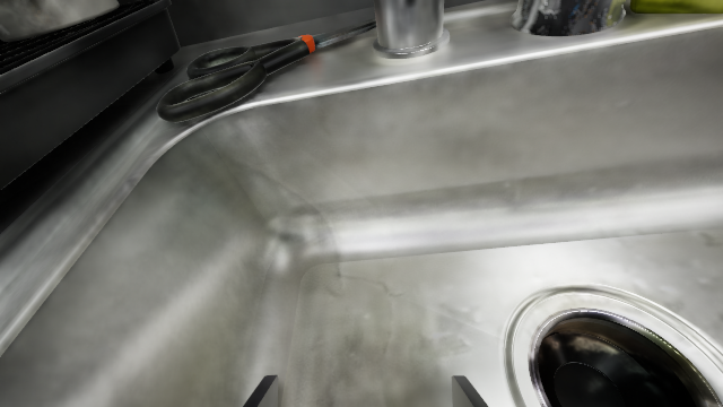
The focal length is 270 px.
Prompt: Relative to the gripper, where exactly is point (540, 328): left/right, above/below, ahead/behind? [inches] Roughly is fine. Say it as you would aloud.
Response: five inches right, one inch up, one inch forward

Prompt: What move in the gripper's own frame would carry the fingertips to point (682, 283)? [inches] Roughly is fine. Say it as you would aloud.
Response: eight inches right, two inches up, one inch forward

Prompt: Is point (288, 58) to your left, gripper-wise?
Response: yes

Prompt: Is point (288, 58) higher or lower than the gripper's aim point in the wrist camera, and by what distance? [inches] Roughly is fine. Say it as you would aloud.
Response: eight inches up

